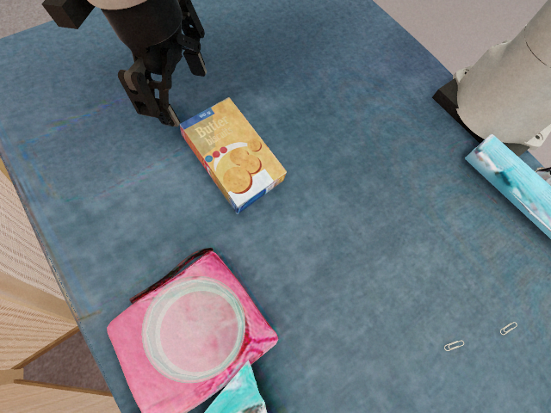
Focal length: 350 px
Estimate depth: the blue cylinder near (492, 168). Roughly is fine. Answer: 54 centimetres.
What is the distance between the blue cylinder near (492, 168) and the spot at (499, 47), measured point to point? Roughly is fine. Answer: Just about 18 centimetres.
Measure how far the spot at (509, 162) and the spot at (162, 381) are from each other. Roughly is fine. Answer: The distance is about 56 centimetres.
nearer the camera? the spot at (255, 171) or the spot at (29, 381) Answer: The spot at (255, 171) is closer to the camera.
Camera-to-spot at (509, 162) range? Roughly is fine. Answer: Close to 53 centimetres.
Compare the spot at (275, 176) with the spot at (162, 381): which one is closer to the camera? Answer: I'd say the spot at (162, 381).
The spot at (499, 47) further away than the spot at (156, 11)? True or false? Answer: True.
